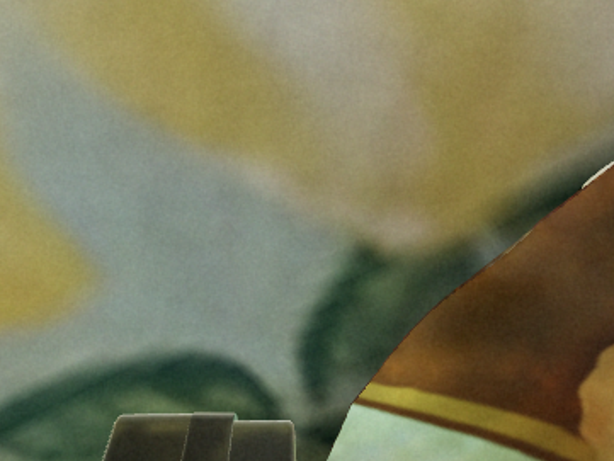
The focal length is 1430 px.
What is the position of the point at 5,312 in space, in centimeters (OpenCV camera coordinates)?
(-2.7, 0.7, 12.9)

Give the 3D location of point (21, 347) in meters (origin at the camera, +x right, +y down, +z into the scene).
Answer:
(-0.026, 0.011, 0.132)

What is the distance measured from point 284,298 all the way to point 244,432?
4.9 cm

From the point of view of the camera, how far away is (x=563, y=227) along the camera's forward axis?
0.283 ft

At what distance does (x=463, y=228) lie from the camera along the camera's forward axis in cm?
12.2

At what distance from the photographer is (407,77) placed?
0.11m

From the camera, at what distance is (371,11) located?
0.11 metres

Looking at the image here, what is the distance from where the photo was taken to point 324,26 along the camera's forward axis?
109 millimetres

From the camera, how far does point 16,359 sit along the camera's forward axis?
13.3 centimetres

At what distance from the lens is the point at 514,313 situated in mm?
97

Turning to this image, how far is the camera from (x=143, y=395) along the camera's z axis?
136 mm

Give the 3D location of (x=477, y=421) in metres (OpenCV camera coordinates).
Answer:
(0.013, 0.015, 0.111)

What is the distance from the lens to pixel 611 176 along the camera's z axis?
0.08 meters

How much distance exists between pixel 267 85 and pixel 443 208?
0.062 ft
